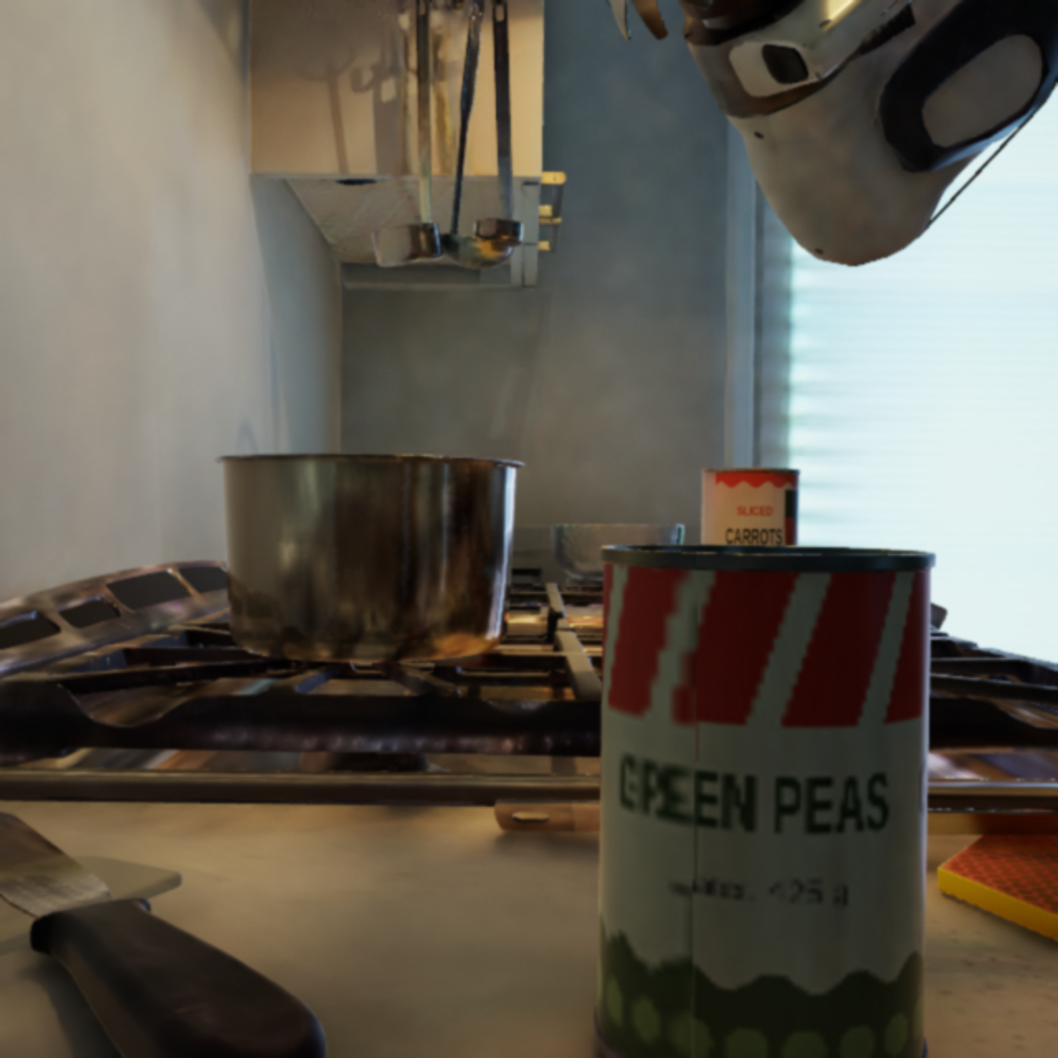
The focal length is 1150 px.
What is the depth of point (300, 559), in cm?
56.7
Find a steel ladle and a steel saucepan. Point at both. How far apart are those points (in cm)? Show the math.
Steel ladle: at (420, 243), depth ≈ 117.9 cm
Steel saucepan: at (372, 567), depth ≈ 56.4 cm
Offset in the image plane ≈ 31.3 cm
Depth offset = 117.9 - 56.4 = 61.5 cm
Total distance = √(offset in the image plane² + depth offset²) = √(31.3² + 61.5²) = 69.0 cm
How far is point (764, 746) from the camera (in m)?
0.23
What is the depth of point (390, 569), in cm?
56.6
